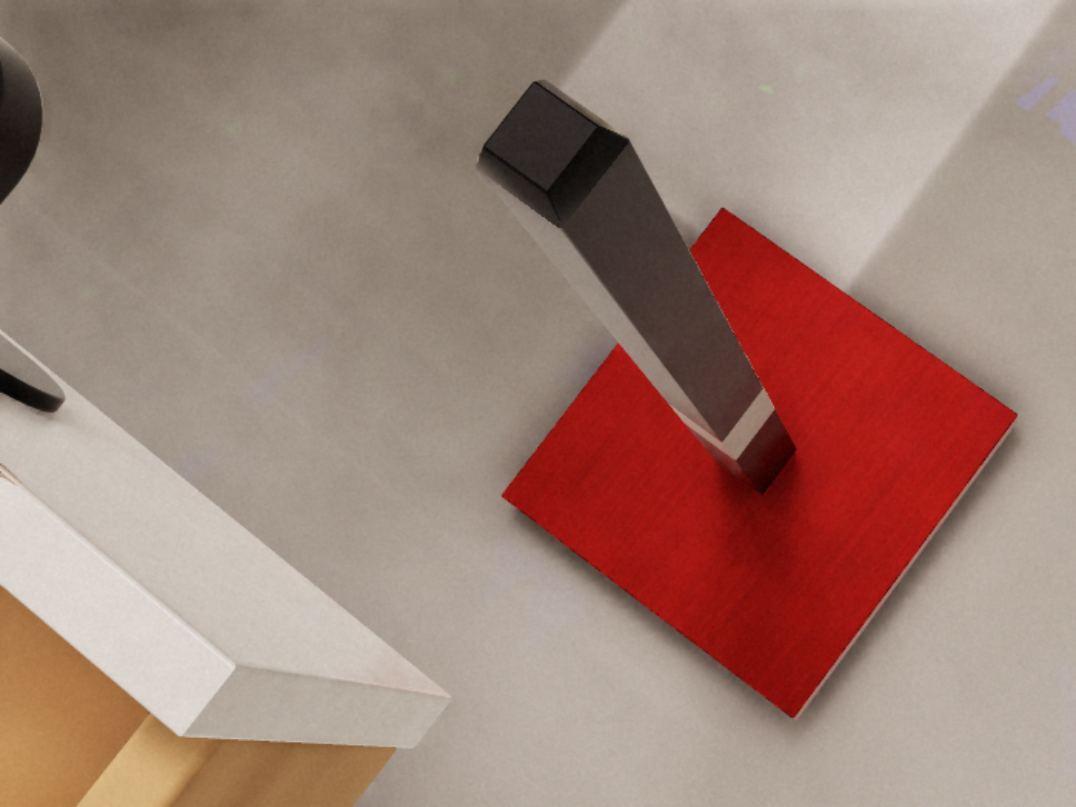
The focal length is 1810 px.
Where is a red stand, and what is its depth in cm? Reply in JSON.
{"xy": [751, 487], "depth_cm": 36.4}
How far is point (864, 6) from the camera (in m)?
0.393
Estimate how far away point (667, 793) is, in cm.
36.6
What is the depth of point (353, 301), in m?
0.392
